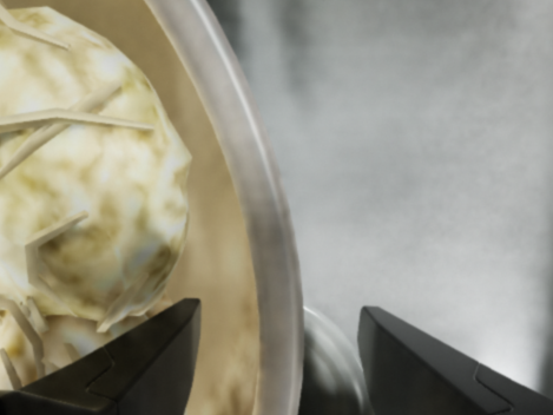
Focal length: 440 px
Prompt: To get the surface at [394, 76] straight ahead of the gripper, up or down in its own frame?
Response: up

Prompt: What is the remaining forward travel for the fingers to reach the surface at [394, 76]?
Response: approximately 5.3 centimetres

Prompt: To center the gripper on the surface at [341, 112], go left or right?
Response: right

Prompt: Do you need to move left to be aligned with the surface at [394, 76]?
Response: no

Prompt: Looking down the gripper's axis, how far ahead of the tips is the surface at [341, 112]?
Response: approximately 5.7 centimetres

